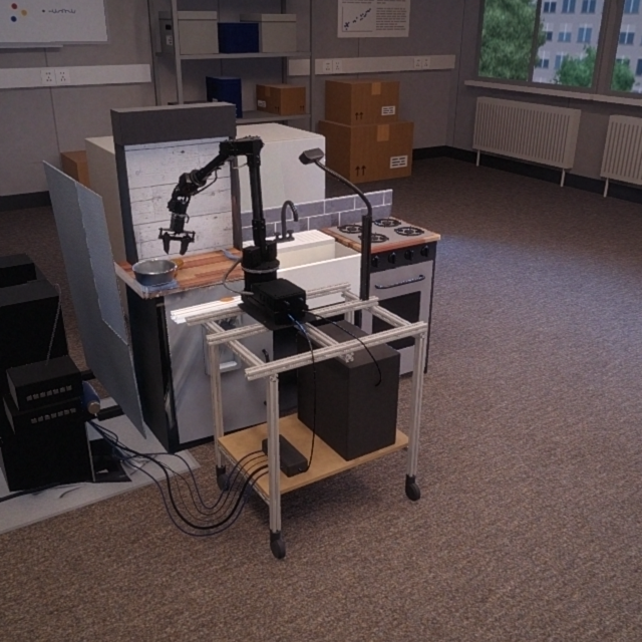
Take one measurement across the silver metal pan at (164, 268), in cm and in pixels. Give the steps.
True span ≈ 11.5 cm
Edge pixels: (135, 276), (175, 267)
Span in pixels = √((175 − 135)² + (276 − 267)²) = 41 px
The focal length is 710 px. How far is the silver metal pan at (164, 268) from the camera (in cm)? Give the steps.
Depth = focal length × true span ÷ span in pixels = 710 × 11.5 ÷ 41 = 199.1 cm
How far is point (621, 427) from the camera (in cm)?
225.3
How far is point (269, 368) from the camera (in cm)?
150.1
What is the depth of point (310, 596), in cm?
159.4
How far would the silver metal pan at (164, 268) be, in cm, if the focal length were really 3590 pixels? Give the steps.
Depth = focal length × true span ÷ span in pixels = 3590 × 11.5 ÷ 41 = 1007.0 cm
